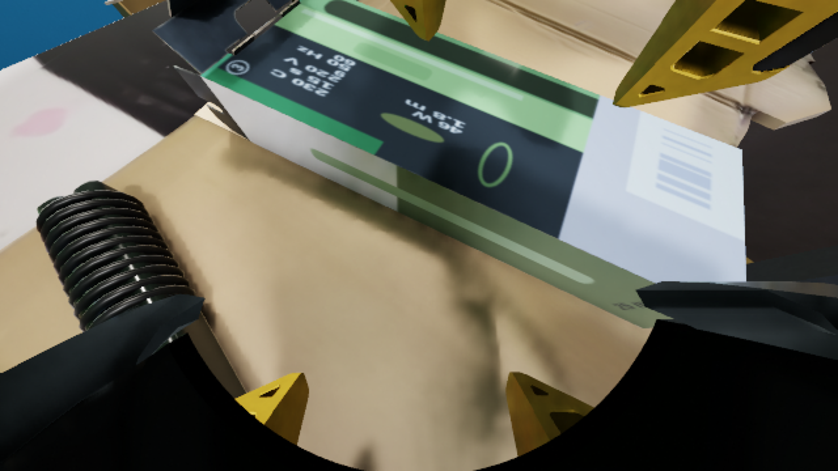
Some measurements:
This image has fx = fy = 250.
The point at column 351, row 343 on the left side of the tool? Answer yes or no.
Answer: yes
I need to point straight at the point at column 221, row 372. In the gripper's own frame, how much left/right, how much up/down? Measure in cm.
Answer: It's 10.5 cm to the left and 3.4 cm down.
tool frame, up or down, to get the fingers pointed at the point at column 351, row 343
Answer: Shift down.
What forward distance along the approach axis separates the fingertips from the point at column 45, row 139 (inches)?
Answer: It's 6.6 in.
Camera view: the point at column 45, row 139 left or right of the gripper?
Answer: Confirmed: left.
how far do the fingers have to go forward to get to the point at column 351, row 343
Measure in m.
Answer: Something like 0.051 m.
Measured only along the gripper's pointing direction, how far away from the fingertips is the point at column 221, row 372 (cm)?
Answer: Around 2.6 cm to go.
